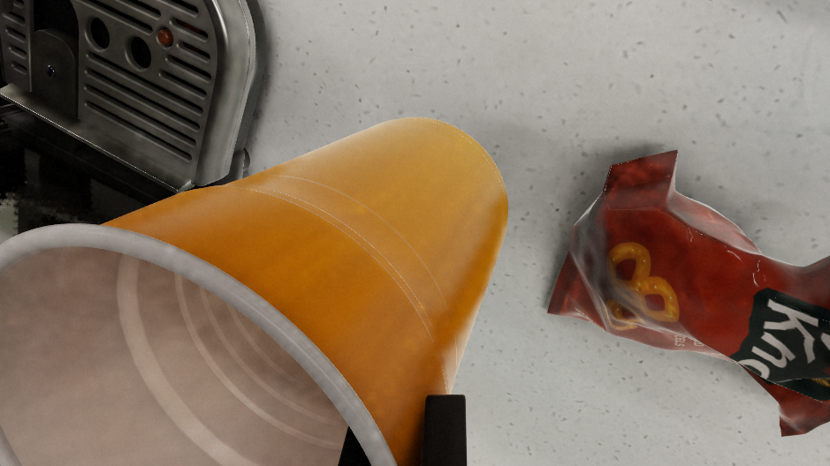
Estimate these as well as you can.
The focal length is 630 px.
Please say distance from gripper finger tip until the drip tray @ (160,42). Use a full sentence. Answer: Measured from the fingertips, the drip tray @ (160,42) is 31.2 cm away.
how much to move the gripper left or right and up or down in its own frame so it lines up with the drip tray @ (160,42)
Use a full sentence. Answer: Aligning the claw with the drip tray @ (160,42) in the gripper's frame takes 16.2 cm left and 2.7 cm up.
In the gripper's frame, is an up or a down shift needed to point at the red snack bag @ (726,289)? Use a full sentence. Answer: In the end effector's frame, the vertical direction toward the red snack bag @ (726,289) is down.
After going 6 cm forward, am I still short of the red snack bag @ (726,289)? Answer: yes
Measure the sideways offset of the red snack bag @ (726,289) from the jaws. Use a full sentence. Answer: With respect to the gripper tips, the lateral displacement of the red snack bag @ (726,289) is 10.9 cm right.
